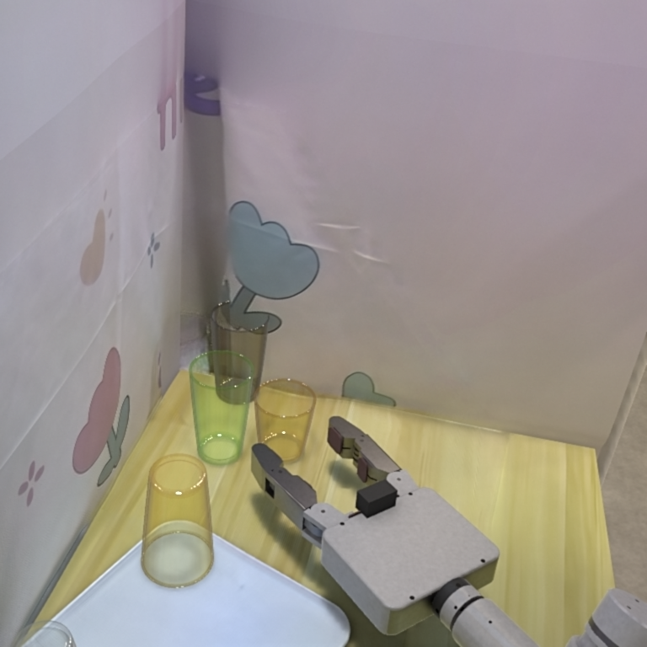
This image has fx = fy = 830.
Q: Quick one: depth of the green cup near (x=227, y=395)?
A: about 102.7 cm
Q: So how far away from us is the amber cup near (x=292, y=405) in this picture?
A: about 114.2 cm
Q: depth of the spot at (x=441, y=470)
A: about 113.3 cm
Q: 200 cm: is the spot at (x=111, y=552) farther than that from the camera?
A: no
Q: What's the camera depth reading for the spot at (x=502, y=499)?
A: about 109.7 cm
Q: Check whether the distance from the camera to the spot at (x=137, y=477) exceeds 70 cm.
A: yes
